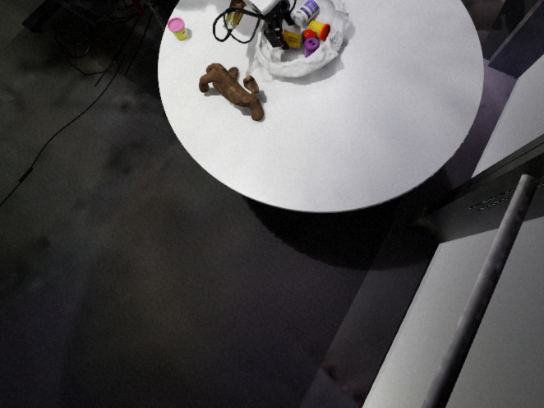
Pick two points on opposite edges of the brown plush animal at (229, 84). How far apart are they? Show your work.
True size ≈ 16.5 cm
Edge pixels: (206, 72), (259, 101)
Size in the image = √((259 - 206)² + (101 - 72)²) = 60 px
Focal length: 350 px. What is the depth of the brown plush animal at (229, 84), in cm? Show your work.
Depth = focal length × true size / size in the image = 350 × 16.5 / 60 = 96.2 cm
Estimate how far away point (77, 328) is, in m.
1.538
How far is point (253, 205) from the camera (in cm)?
169.4
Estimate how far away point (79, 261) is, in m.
1.619
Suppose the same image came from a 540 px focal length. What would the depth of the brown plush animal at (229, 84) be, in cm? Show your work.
Depth = focal length × true size / size in the image = 540 × 16.5 / 60 = 148.5 cm
